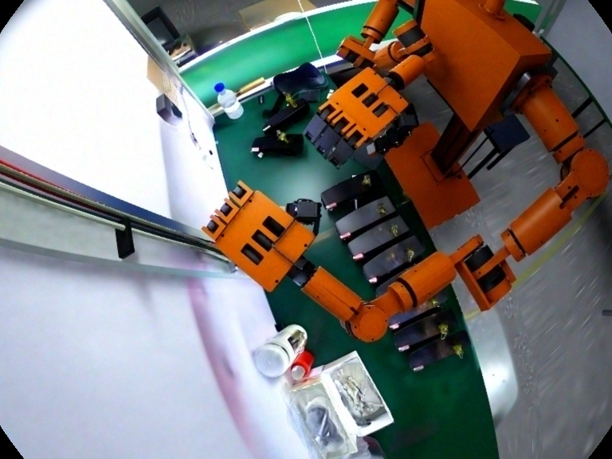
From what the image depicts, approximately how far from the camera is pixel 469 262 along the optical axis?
1.464 feet

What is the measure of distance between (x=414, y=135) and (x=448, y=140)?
293mm

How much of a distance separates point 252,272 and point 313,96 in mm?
781

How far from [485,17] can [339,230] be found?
69.6cm

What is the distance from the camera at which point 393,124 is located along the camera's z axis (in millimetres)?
462

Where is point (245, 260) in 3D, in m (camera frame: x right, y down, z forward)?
(-0.096, 0.049, 0.390)

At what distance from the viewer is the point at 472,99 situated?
1.551 feet

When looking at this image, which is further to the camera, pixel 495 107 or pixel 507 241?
pixel 495 107

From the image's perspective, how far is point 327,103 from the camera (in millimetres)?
430

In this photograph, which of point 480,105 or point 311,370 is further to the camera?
point 311,370

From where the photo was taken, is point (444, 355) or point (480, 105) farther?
point (444, 355)

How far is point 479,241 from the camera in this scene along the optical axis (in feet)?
1.457

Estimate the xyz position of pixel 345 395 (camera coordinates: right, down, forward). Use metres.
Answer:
(0.121, 0.509, 0.645)

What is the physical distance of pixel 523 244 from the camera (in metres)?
0.354

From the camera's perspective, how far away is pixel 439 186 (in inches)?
48.57

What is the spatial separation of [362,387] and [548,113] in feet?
2.803

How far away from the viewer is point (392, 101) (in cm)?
43.7
